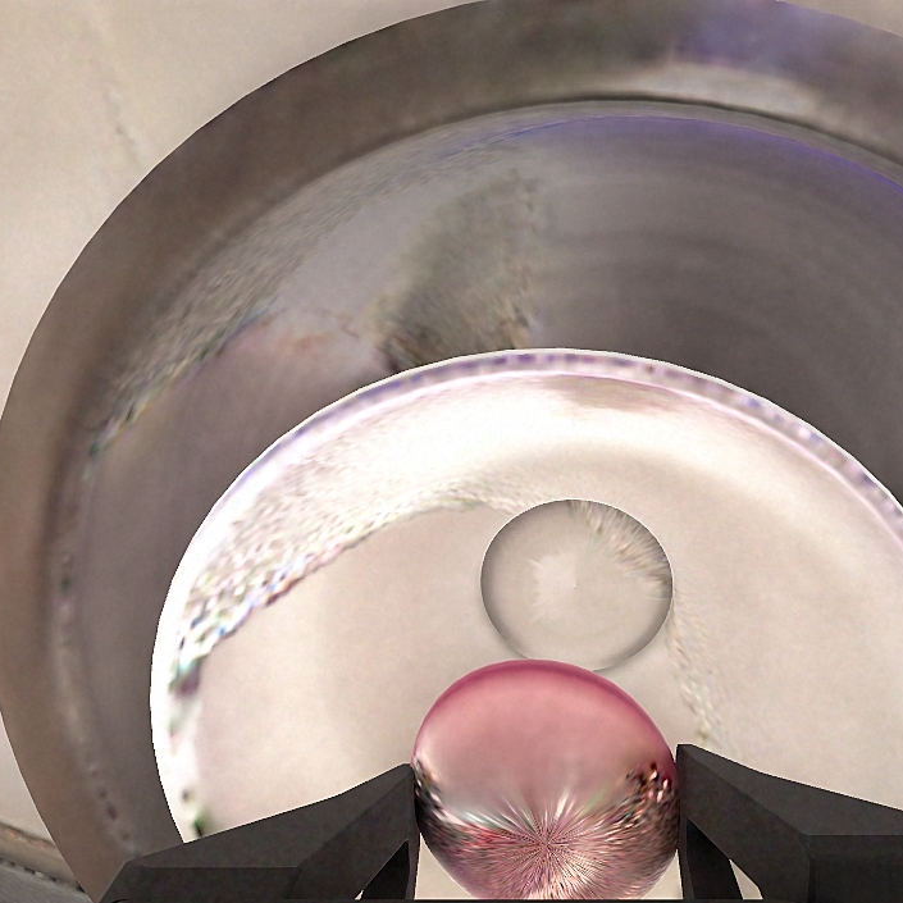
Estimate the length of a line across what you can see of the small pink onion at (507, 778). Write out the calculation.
Real span ≈ 4.2 cm
Edge pixels: (414, 778), (678, 778)
Span in pixels = 678 - 414 = 264 px
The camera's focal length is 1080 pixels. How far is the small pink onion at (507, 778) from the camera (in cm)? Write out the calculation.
Distance = focal length × real span / span in pixels = 1080 × 4.2 / 264 = 17.2 cm
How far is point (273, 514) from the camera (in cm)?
17.1
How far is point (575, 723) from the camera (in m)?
0.165
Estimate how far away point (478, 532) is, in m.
0.224
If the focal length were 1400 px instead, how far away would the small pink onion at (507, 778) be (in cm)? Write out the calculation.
Distance = focal length × real span / span in pixels = 1400 × 4.2 / 264 = 22.3 cm
